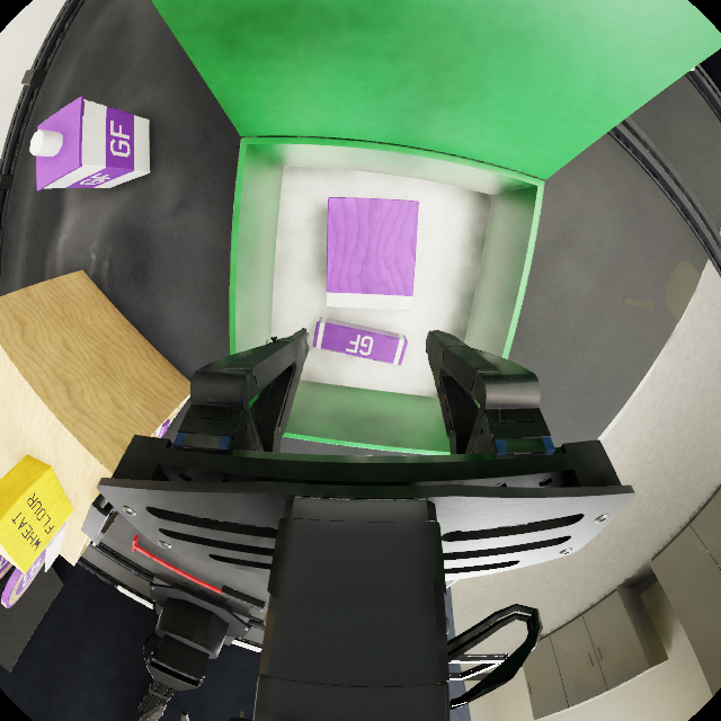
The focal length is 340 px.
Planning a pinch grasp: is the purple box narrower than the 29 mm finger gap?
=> No.
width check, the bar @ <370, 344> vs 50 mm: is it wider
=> No.
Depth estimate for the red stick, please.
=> 417 mm.
